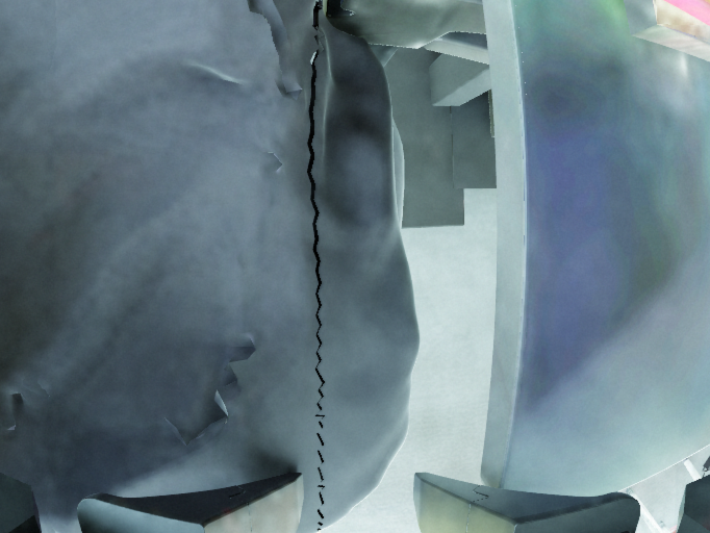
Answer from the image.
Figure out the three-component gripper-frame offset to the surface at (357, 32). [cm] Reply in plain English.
Estimate: 0.0 centimetres left, 16.9 centimetres up and 1.7 centimetres forward.
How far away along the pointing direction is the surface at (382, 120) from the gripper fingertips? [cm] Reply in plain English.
1.4 centimetres or so.
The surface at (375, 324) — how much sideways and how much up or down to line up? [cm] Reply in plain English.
Shift it 0.6 centimetres right and 5.4 centimetres up.
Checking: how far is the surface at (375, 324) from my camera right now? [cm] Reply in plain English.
It's 13.9 centimetres away.
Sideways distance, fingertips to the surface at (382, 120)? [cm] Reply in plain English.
Estimate: 0.9 centimetres right.
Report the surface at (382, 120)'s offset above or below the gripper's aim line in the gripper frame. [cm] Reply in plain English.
About 12.8 centimetres up.
